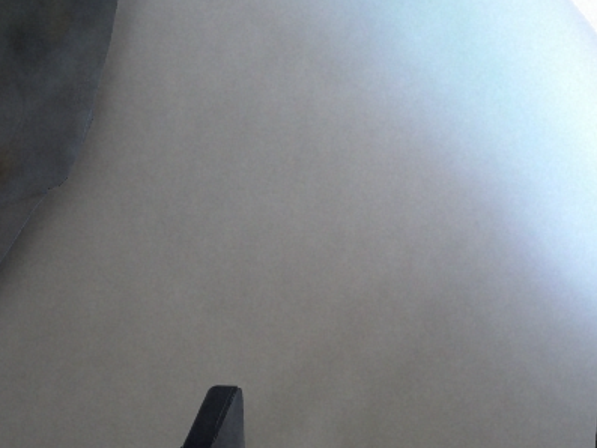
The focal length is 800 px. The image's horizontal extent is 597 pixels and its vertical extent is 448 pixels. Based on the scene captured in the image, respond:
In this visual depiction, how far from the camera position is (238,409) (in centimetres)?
18.7

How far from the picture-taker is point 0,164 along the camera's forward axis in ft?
0.933

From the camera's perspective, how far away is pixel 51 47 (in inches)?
10.17

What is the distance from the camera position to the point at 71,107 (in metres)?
0.290

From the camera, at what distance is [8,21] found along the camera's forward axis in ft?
0.832

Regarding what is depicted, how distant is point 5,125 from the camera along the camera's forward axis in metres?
0.265

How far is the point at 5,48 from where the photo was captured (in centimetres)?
24.7

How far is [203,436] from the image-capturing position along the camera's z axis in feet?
0.542

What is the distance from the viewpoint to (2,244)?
0.307m
